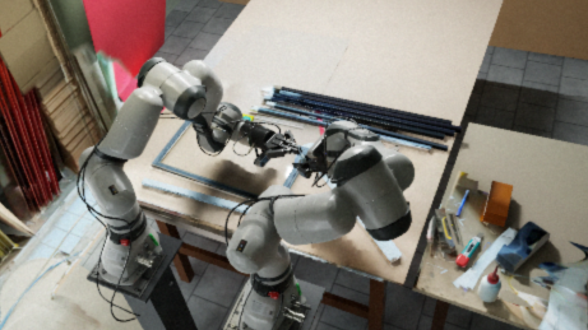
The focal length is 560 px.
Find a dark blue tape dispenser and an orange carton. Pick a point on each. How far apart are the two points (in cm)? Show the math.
Dark blue tape dispenser: at (510, 254), depth ~ 166.4 cm
Orange carton: at (494, 217), depth ~ 177.8 cm
Offset across the image ~ 9.5 cm
Depth offset = 177.8 - 166.4 = 11.4 cm
Straight-line distance = sqrt(offset across the image**2 + depth offset**2) = sqrt(9.5**2 + 11.4**2) = 14.8 cm
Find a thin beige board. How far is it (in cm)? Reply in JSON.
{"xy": [304, 64], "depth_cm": 243.6}
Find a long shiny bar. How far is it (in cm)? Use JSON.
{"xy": [304, 120], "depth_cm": 218.3}
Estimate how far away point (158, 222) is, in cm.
234.5
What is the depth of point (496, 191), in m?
1.823
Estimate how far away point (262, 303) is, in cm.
153.9
